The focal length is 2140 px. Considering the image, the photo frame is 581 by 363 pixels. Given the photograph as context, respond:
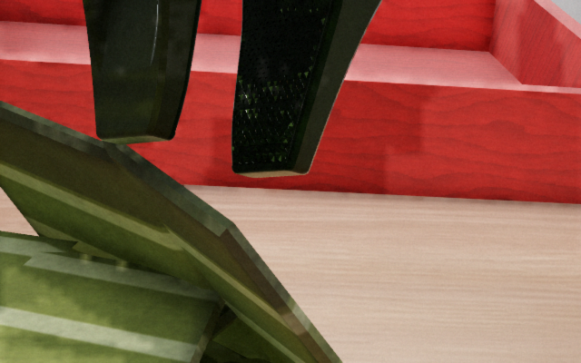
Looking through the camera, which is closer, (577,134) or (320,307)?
(320,307)

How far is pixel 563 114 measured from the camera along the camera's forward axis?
72.0cm

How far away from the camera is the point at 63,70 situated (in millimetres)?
685

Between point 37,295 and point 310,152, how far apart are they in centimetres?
7.9

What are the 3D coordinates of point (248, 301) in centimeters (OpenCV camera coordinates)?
(-0.9, 2.6, 45.8)

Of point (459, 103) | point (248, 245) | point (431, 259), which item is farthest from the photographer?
point (459, 103)

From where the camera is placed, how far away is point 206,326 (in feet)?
1.556

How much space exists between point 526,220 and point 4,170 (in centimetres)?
24.6

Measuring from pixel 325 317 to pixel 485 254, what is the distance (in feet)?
0.284

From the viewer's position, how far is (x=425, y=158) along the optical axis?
0.716 m

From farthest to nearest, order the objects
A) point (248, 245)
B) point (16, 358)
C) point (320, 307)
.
1. point (320, 307)
2. point (16, 358)
3. point (248, 245)

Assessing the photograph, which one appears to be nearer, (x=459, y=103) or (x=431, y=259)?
(x=431, y=259)

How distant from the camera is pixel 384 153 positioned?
0.713 metres

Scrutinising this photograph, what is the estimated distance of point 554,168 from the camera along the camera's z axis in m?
0.725

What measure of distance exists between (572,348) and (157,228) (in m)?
0.171

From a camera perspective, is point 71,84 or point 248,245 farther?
point 71,84

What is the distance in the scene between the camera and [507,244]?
2.239ft

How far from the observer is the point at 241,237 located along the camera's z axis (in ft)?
1.388

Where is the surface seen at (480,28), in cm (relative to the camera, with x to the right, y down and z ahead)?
(8.1, -6.5, 91.4)

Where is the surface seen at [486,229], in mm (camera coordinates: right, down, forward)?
(64, 16, 695)

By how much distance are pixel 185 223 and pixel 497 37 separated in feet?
1.578

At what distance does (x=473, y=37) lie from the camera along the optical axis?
0.915 metres

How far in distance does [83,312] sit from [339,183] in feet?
0.798
